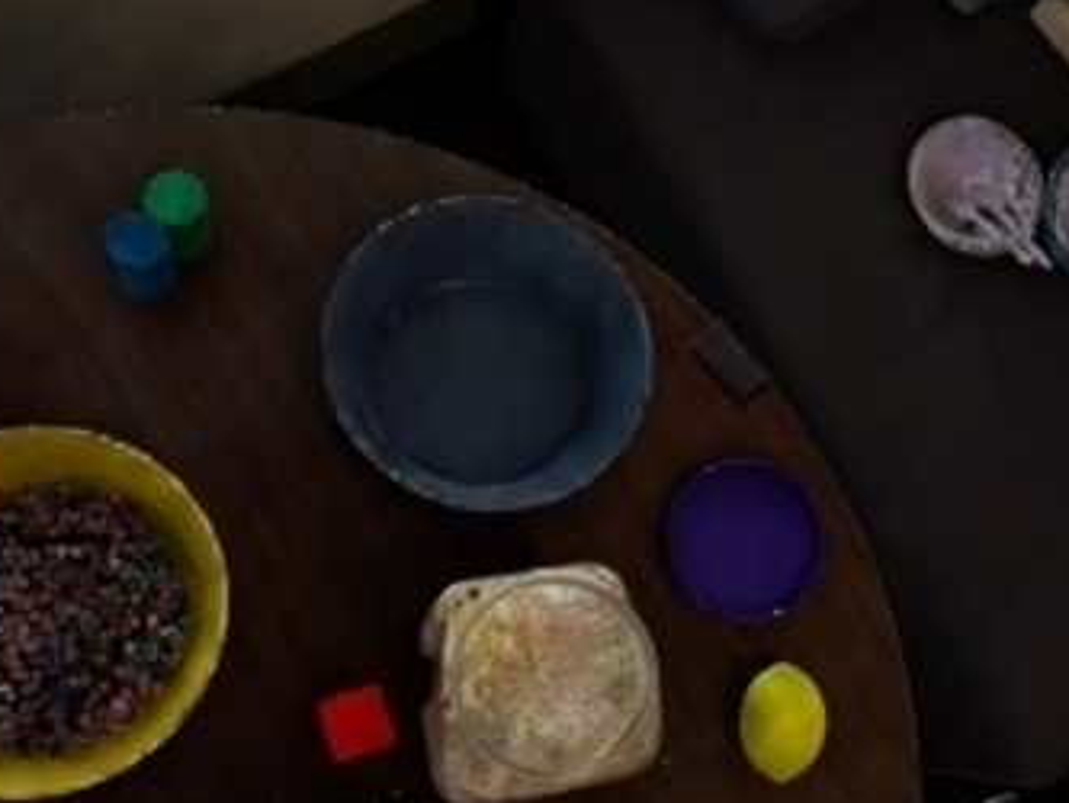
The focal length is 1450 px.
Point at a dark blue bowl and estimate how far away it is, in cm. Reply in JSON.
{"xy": [550, 345], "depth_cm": 83.5}
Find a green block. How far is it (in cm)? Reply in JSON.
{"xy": [171, 210], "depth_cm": 74.7}
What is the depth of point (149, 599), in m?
0.727
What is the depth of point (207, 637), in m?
0.709
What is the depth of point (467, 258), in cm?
81.6
